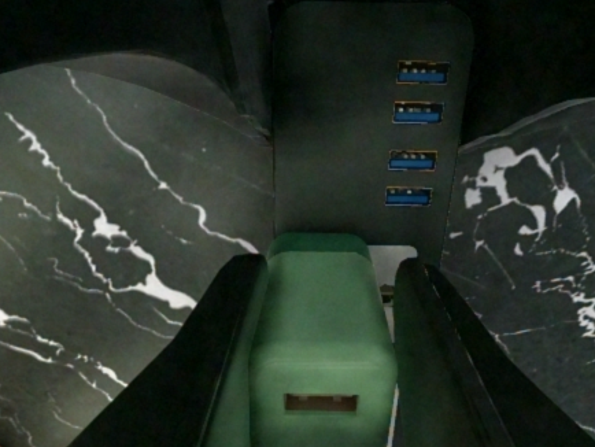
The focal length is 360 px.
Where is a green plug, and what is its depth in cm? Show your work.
Pixel: (331, 413)
Edges: (248, 368), (397, 371)
Size in the image = sqrt((397 - 248)^2 + (371 - 368)^2) = 149 px
True size: about 2.4 cm
Distance = focal length * true size / size in the image = 360 * 2.4 / 149 = 5.8 cm
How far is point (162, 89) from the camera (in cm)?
5.7
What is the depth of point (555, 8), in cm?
6.0
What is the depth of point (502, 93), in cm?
7.5
